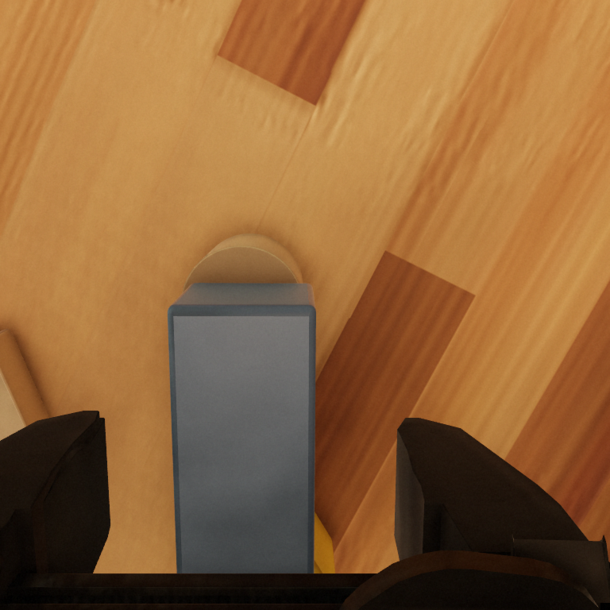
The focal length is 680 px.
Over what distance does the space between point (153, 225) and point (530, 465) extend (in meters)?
0.123

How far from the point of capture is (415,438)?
0.366 ft

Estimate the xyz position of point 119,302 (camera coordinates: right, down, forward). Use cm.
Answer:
(-5.0, -0.1, 18.1)

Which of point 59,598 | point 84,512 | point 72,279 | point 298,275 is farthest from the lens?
point 72,279

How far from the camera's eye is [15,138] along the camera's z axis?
17.3cm

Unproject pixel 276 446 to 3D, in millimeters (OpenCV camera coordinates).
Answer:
(-5, 27, 128)

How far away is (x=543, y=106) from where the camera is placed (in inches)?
6.81

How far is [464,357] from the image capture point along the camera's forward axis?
18.6 cm

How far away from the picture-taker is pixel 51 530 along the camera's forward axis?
0.092 m

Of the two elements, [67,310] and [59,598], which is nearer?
[59,598]

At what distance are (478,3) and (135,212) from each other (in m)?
0.101

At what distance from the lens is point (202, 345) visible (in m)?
0.124

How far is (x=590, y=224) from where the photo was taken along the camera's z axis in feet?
0.587

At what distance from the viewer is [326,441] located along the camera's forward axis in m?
0.190

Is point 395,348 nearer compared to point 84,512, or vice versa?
point 84,512

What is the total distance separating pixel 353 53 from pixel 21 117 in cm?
8.5

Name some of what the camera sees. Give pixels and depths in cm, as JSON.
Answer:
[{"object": "blue block", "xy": [237, 523], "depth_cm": 13.1}]

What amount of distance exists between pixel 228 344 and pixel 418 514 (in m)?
0.048
